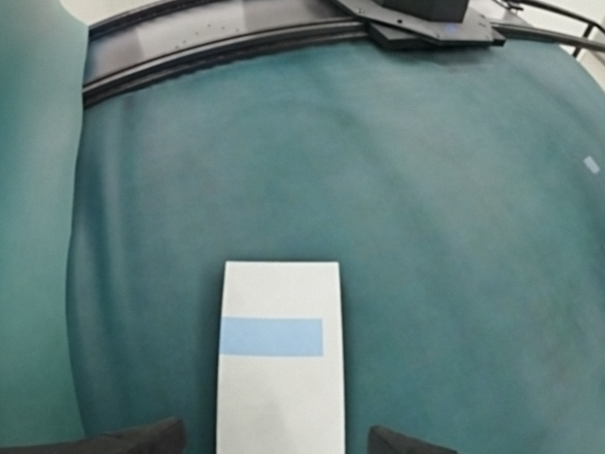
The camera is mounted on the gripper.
Along the line the hand is pointing, how far ahead of the fingertips does the long board at <291, 365> lie? In cm, please. Format: JSON -> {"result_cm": 4.1}
How far should you strafe to line up with the long board at <291, 365>? In cm, please. Format: JSON Count right as positive. -> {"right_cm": 0.4}
What's the move from fingertips to the spot at pixel <578, 414>, per gripper axis? In cm, please. Format: JSON Use signs: + is right and down and forward. -> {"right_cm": 18.0, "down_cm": 5.6, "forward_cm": 2.7}
Find the distance between the spot at pixel <412, 332> and the camera. In cm, please. Format: JSON -> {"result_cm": 14.2}
Find the gripper-frame vertical offset from the pointing axis to the long board at <291, 365>. In cm, please. Format: JSON Count down as positive. -> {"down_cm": -0.4}
In this picture, the spot at pixel <37, 141> is left of the gripper or right? Format: JSON -> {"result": "left"}
by how far is the spot at pixel <412, 332> above or below the gripper axis in the wrist cam image
In cm, please. Format: JSON Count down as positive. -> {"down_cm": -0.7}
Does the hand have to go higher or lower in its camera image to point at the spot at pixel <37, 141>? Format: JSON -> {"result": "up"}
